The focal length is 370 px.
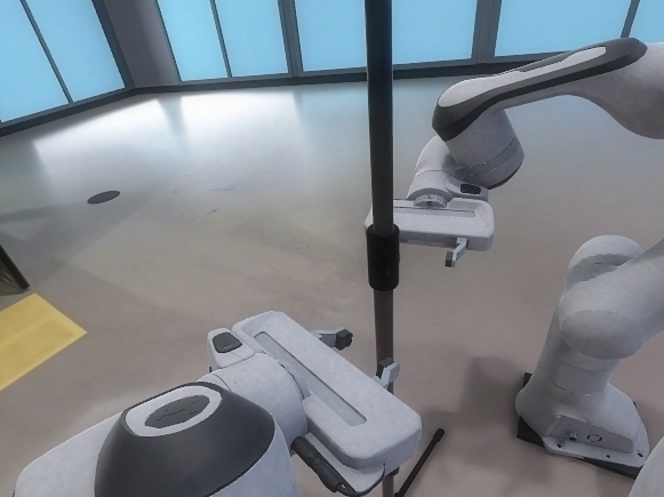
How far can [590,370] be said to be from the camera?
650 millimetres

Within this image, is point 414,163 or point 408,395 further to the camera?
point 414,163

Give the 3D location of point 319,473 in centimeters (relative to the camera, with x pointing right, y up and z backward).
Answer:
(-0.9, -15.8, -24.8)

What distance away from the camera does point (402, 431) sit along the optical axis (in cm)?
27.1

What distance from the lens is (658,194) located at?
1550mm

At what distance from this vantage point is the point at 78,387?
97.1 centimetres

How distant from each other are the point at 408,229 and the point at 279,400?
15.96 inches

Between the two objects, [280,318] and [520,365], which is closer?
[280,318]

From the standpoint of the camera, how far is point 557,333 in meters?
0.69

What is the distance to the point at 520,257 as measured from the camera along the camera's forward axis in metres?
1.29

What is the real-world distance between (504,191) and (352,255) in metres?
0.80

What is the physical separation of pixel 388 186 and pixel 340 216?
1385mm

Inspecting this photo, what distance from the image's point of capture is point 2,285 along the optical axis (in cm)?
147.4

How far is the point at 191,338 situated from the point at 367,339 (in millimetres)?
540

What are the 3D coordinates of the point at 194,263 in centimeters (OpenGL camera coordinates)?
(-56.4, -6.5, -146.7)

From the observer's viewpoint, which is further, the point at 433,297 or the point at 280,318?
the point at 433,297

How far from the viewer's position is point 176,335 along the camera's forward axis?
111.8cm
